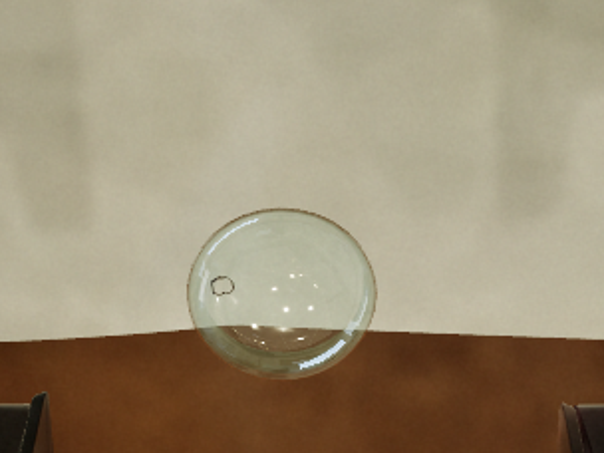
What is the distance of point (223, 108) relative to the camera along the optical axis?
0.134 meters

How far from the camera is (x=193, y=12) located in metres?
0.130

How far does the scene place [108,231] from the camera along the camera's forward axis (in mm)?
140

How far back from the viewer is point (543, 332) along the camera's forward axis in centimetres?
14.7

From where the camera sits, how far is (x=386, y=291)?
0.474 ft

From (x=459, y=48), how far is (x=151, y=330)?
0.147 feet

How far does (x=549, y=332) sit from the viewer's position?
5.80 inches

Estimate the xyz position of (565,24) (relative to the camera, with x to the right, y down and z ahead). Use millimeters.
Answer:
(26, -20, 130)

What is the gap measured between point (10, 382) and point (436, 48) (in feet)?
0.203

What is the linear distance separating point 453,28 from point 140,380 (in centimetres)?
5.4

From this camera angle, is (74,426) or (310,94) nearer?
(310,94)

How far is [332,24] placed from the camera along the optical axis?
13.0 centimetres

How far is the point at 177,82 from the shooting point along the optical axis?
13.3 centimetres

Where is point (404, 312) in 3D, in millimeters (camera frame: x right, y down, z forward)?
(11, 9, 146)
